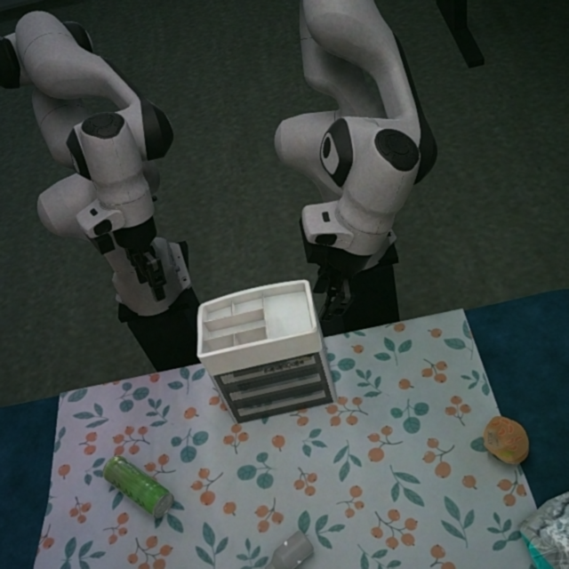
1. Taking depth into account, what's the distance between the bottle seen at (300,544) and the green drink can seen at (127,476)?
The bottle seen at (300,544) and the green drink can seen at (127,476) are 0.37 m apart.
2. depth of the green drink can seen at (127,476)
The camera depth at the green drink can seen at (127,476) is 1.36 m.
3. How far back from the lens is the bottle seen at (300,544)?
From the viewpoint of this photo, the bottle seen at (300,544) is 1.22 m away.
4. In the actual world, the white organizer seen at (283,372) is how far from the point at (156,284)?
The white organizer seen at (283,372) and the point at (156,284) sit about 0.29 m from each other.
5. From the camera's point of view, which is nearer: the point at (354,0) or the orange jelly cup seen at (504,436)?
Between the point at (354,0) and the orange jelly cup seen at (504,436), the one more in the foreground is the point at (354,0).
